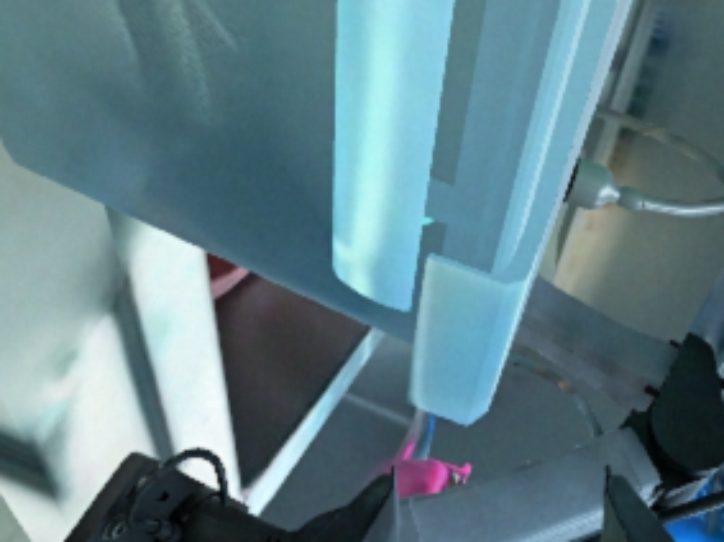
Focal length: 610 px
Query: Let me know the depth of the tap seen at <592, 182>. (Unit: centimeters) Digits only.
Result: 49
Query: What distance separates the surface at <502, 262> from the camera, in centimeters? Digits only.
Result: 13
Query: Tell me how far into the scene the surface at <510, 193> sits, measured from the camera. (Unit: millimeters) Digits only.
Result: 124
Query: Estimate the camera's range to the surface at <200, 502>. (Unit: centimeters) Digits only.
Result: 43
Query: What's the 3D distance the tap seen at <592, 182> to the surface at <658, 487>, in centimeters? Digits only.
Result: 24
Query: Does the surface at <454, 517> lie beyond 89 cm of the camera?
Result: nope
